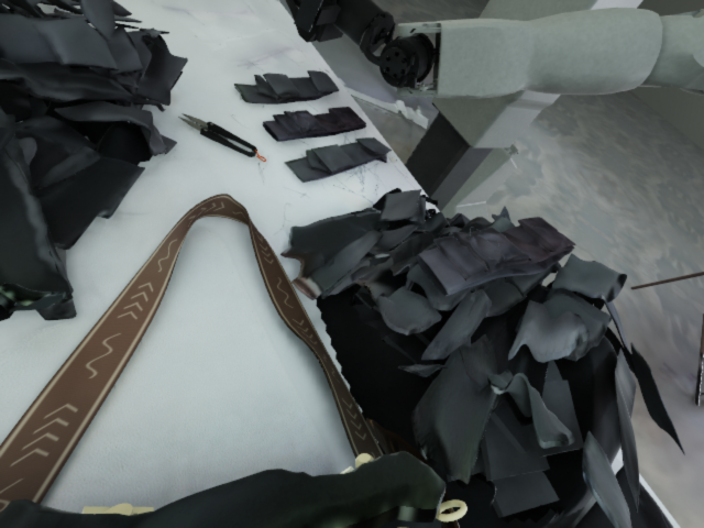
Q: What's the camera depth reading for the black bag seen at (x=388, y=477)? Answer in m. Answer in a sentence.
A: The scene depth at the black bag seen at (x=388, y=477) is 0.199m.
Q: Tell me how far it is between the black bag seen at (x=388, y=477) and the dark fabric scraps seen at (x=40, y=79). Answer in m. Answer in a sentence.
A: The distance separating the black bag seen at (x=388, y=477) and the dark fabric scraps seen at (x=40, y=79) is roughly 0.424m.
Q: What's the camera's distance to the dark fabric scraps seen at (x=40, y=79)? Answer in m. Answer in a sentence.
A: The dark fabric scraps seen at (x=40, y=79) appear at a camera distance of 0.347m.
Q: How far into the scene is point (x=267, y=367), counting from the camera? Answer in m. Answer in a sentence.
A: Point (x=267, y=367) lies at roughly 0.366m from the camera.
